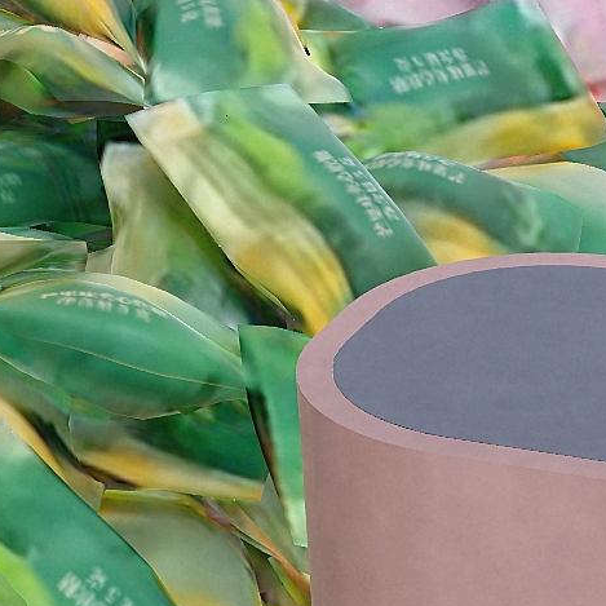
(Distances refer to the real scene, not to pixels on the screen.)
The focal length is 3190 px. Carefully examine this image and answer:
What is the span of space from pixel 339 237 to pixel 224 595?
0.221 ft

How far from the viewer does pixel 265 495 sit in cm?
57.1

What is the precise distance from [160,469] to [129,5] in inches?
4.94

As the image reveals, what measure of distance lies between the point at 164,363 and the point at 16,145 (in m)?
0.10

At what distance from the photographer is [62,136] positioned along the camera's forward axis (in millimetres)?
639

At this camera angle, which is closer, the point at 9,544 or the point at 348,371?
the point at 348,371

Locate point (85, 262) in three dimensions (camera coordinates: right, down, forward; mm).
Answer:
(-39, -7, 577)

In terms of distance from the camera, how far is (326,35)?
0.68 metres

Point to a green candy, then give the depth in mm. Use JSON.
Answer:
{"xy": [308, 206], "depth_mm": 580}

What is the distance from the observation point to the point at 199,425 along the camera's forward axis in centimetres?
57.0

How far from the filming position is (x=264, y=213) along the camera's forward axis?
0.58 metres

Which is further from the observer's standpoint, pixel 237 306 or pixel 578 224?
pixel 578 224

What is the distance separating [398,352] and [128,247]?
0.27 m

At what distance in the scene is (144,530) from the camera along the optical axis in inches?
22.40

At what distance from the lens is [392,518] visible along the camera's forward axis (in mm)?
304

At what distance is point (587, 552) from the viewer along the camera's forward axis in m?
0.30

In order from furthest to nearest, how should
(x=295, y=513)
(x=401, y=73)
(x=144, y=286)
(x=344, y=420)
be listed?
(x=401, y=73) → (x=144, y=286) → (x=295, y=513) → (x=344, y=420)

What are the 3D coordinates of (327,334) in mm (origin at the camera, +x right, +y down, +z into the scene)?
(3, 3, 326)
